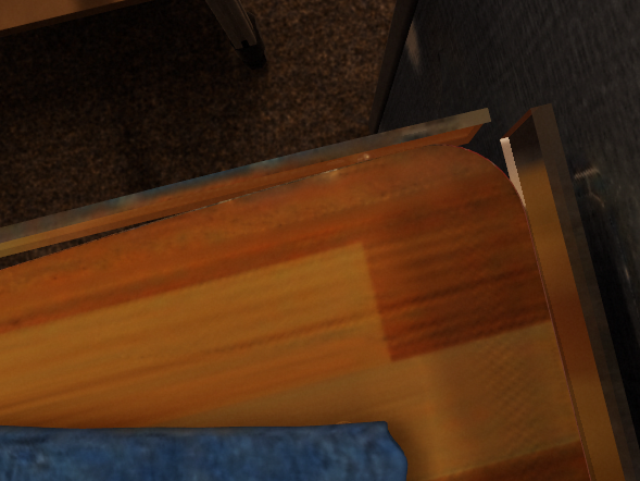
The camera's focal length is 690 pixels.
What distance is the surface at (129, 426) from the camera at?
around 16.8 cm
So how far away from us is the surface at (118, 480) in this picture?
around 16.2 cm
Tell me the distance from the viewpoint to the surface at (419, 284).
around 16.4 cm
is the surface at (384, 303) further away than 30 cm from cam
no
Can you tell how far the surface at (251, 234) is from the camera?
around 16.8 cm
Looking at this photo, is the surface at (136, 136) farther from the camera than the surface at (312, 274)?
yes
